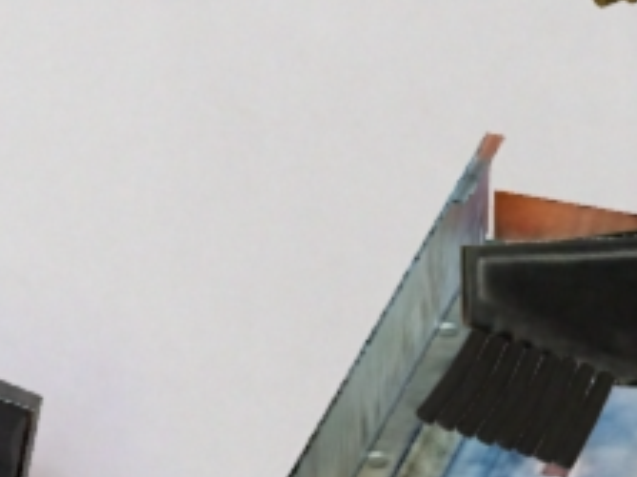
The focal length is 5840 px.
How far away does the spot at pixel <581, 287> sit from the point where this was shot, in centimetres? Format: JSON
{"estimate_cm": 112.6}

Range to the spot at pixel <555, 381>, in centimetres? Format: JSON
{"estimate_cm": 112.3}

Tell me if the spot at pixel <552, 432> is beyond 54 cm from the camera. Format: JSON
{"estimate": true}

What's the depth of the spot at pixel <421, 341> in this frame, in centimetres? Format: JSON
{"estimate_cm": 122.3}

